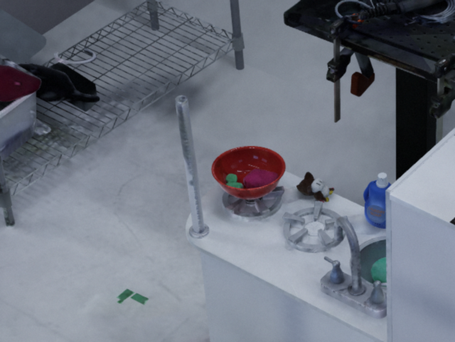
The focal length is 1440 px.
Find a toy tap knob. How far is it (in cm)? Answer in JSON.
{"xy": [375, 295], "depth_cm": 283.6}
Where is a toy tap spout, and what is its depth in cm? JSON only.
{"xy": [356, 278], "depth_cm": 285.2}
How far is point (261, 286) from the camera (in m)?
2.983
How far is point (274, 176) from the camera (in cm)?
311.7
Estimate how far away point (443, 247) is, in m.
2.524
